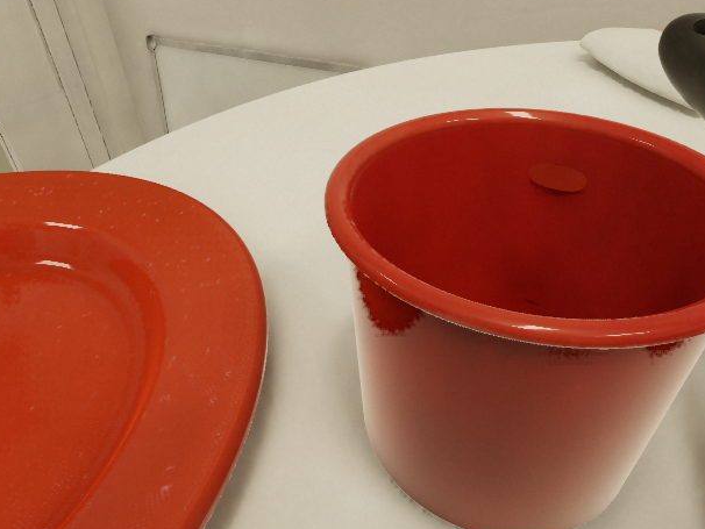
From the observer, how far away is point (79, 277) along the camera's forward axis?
22.3 centimetres

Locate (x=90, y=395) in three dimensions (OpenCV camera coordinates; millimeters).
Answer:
(-86, 43, 171)

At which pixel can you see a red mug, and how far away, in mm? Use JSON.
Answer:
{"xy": [481, 264], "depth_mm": 176}

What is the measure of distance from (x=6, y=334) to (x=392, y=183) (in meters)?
0.16

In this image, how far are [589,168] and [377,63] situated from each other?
2.773 ft

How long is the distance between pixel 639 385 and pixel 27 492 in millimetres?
158

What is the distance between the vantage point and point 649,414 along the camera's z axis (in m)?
0.10

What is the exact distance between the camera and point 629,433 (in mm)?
104

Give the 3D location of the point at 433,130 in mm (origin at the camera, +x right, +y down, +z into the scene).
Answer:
(23, -38, 143)

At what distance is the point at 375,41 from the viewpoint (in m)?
0.89

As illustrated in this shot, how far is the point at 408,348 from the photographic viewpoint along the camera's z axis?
0.10 meters

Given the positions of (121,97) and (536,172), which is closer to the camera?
(536,172)

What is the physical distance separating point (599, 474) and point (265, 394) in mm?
101

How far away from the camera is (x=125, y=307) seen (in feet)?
0.68

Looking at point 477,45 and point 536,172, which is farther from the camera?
point 477,45

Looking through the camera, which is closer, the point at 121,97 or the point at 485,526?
the point at 485,526

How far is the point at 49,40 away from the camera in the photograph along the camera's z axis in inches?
44.99

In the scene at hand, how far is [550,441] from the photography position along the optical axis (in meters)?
0.10
